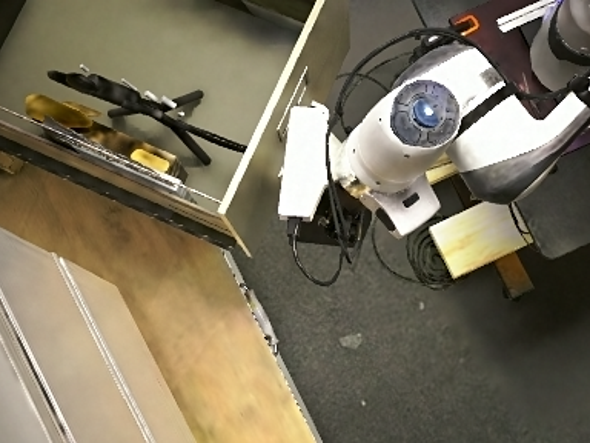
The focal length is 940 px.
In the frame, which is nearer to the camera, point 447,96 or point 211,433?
point 447,96

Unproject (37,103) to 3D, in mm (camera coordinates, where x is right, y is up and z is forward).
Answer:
(-350, 160, 1280)

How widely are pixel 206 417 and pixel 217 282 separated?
0.21 m

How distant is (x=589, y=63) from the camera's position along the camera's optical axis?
1463 mm

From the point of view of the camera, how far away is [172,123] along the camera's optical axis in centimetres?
126.4

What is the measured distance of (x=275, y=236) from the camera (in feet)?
7.85

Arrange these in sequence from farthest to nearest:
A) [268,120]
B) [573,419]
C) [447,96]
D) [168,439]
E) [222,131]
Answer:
[573,419], [222,131], [168,439], [268,120], [447,96]

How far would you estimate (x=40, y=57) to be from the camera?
1.42m

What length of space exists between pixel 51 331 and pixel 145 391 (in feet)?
0.98

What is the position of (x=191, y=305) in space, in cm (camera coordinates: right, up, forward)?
(-16.2, -13.1, 146.8)

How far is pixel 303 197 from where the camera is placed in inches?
41.49

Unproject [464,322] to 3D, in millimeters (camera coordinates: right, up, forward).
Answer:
(419, -249, 2319)

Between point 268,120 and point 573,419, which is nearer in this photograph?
point 268,120

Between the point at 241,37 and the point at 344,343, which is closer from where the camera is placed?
the point at 241,37

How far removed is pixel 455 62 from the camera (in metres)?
0.98

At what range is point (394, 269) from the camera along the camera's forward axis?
2.36 meters

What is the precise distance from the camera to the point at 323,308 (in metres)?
2.35

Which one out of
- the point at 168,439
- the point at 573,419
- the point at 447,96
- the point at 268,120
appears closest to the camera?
the point at 447,96

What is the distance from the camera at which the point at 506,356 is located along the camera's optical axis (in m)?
2.30

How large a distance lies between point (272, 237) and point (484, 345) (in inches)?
23.28

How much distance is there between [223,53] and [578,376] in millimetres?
1335

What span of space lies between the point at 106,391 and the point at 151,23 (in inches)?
24.45

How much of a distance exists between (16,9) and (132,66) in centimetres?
19.7
